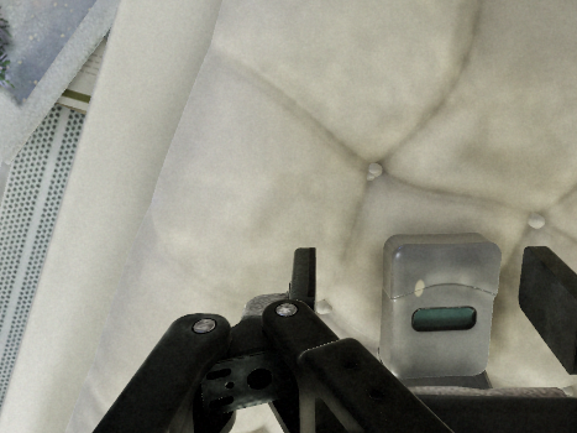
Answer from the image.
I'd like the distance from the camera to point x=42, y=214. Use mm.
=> 457 millimetres.
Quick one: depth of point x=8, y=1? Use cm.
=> 36.4 centimetres.
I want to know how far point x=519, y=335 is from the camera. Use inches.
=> 7.8 inches.
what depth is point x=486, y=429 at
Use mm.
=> 87 millimetres.
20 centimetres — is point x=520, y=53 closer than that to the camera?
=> Yep.
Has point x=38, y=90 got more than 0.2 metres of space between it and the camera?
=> Yep.
